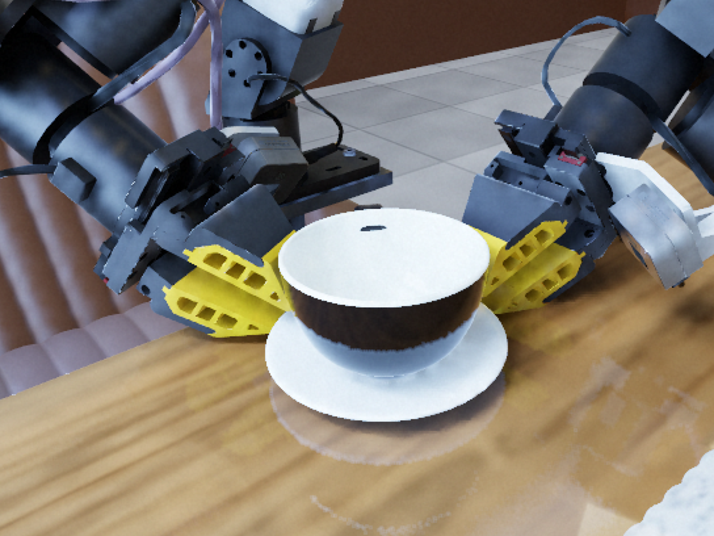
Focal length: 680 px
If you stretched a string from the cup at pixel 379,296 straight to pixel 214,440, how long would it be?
around 12.1 cm

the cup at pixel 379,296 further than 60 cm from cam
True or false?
false

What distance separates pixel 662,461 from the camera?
around 29.8 cm

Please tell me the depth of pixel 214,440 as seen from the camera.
around 32.9 cm

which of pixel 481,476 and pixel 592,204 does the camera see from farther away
pixel 592,204

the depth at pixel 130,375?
around 37.7 cm

